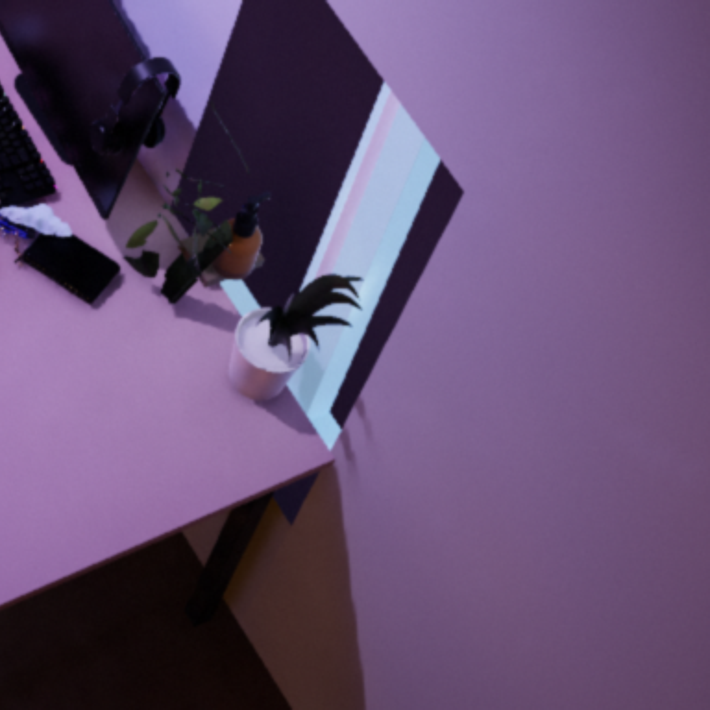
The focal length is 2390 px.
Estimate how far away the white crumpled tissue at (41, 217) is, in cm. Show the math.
Physical size ≈ 11.8 cm
Opposite edges: (13, 207), (70, 228)
Size in pixels = √((70 - 13)² + (228 - 207)²) = 61 px
Depth = focal length × physical size / size in pixels = 2390 × 11.8 / 61 = 462.3 cm
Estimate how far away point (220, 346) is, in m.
4.511
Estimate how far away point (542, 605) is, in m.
3.996
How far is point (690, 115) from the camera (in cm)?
324.2
